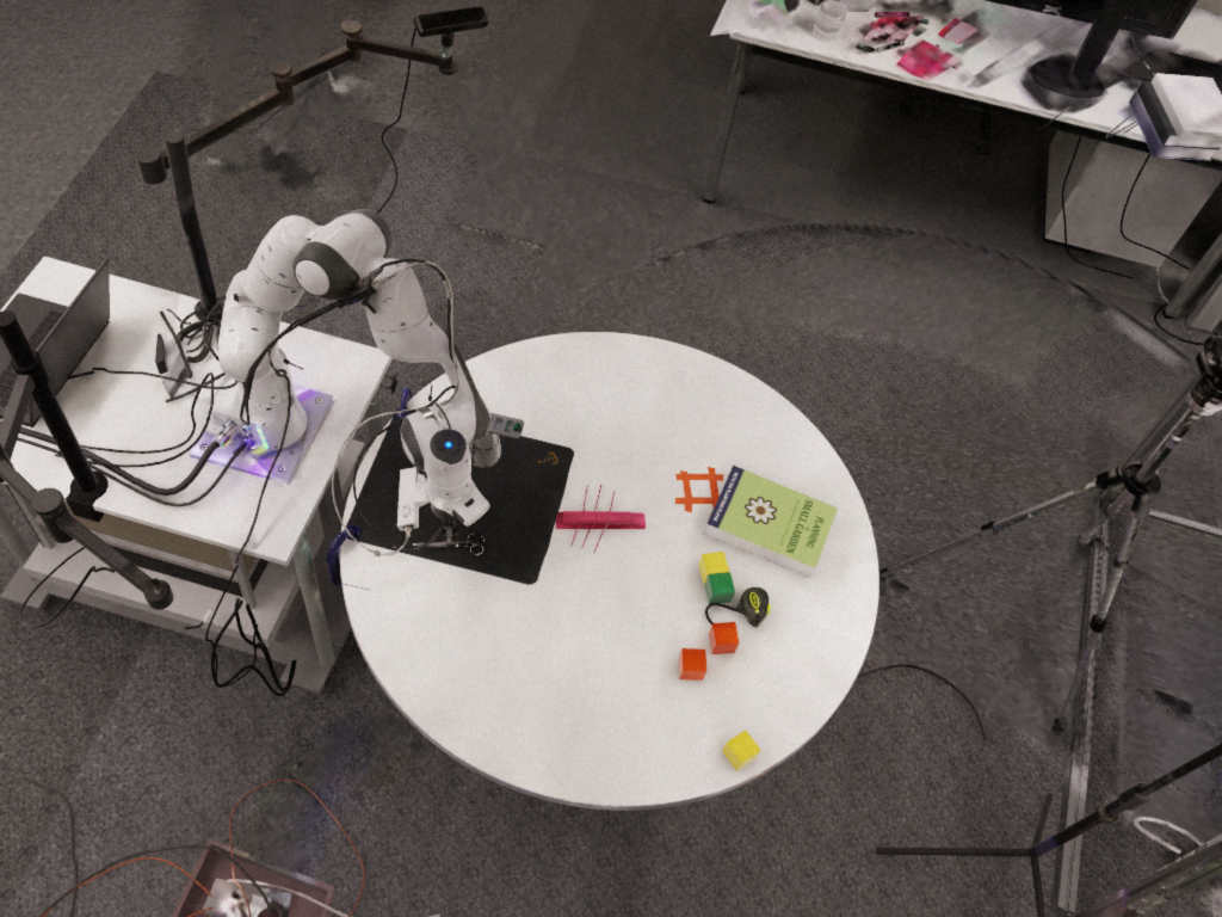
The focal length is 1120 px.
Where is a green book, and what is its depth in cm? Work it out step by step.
Location: (748, 527)
Endpoints: (718, 499), (824, 543)
Apparent size = √((824 − 718)² + (543 − 499)²) = 115 px
Physical size ≈ 25.2 cm
Distance = focal length × physical size / apparent size = 1120 × 25.2 / 115 = 245.4 cm
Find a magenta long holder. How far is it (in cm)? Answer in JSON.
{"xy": [565, 523], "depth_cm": 249.1}
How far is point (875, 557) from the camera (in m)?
2.532
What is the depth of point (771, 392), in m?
2.769
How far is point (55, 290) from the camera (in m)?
2.688
